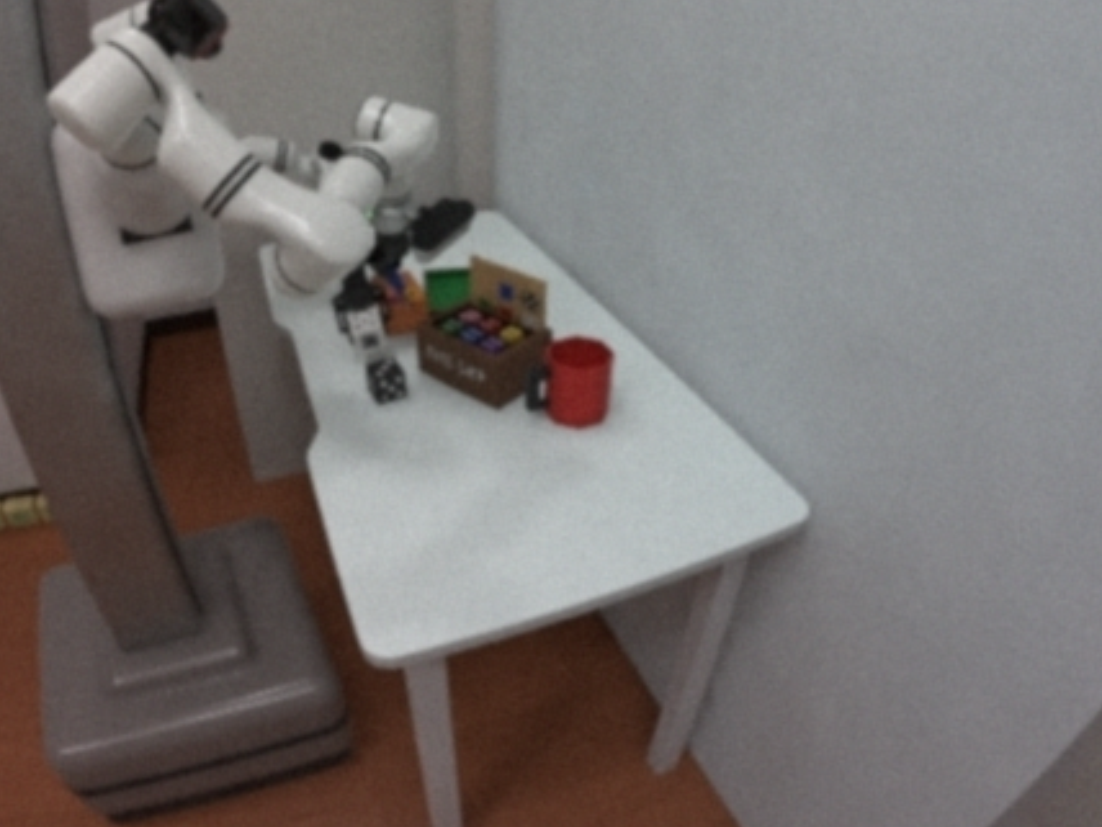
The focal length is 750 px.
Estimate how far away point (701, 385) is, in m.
1.106
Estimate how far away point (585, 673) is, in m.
1.496
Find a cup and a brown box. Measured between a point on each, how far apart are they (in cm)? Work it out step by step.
Cup: pixel (572, 374), depth ≈ 100.6 cm
Brown box: pixel (508, 385), depth ≈ 108.3 cm
Offset in the image plane ≈ 8.7 cm
Depth offset = 108.3 - 100.6 = 7.7 cm
Total distance = sqrt(offset in the image plane^2 + depth offset^2) = sqrt(8.7^2 + 7.7^2) = 11.6 cm
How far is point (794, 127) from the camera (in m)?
0.807
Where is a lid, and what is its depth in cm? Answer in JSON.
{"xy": [521, 300], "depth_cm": 112.8}
